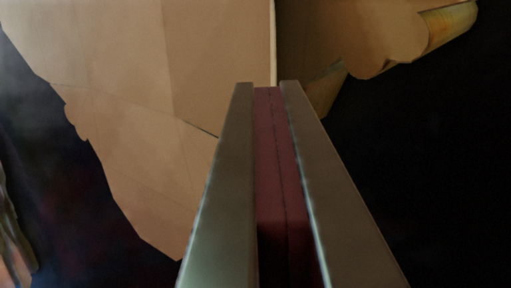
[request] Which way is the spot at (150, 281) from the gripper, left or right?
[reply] Left.
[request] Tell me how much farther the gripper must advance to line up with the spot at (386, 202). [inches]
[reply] 4.3 in.
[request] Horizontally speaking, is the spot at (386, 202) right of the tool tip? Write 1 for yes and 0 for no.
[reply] 1
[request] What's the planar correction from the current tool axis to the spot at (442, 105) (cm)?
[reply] 8.5 cm to the right; 3.2 cm down.
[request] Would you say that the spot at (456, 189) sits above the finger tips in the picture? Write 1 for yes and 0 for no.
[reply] 0.
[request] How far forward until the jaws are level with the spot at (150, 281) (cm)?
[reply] 24.8 cm.
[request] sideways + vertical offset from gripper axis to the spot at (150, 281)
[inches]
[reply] 4.5 in to the left; 11.4 in down.
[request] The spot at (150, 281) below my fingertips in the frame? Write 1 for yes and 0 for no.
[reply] 1.
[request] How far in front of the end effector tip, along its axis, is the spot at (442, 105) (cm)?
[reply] 10.1 cm.
